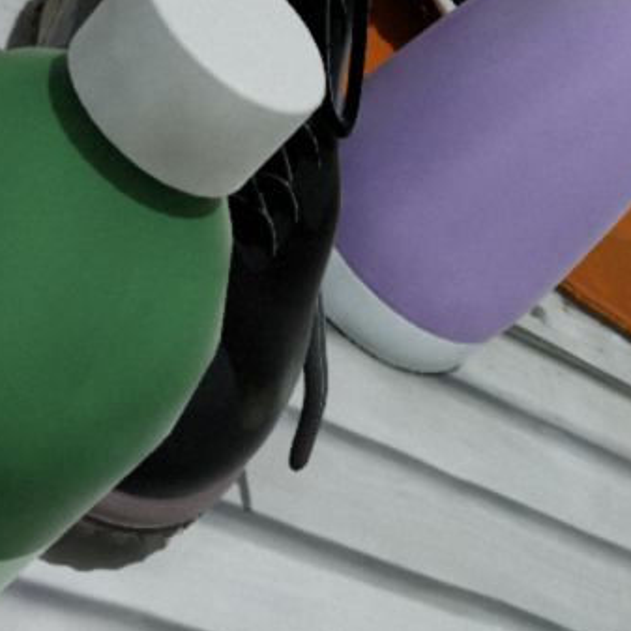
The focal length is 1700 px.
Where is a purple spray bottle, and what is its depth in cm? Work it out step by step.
Position in the image: (519, 175)
Edge pixels: (422, 31), (615, 224)
Span in the image = √((615 − 422)² + (224 − 31)²) = 273 px
True span ≈ 7.6 cm
Depth = focal length × true span / span in the image = 1700 × 7.6 / 273 = 47.3 cm
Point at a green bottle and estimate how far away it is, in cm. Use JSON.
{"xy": [2, 364], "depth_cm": 21.6}
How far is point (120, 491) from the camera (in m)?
0.35
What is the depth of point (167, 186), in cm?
21.5
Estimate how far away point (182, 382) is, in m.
0.23
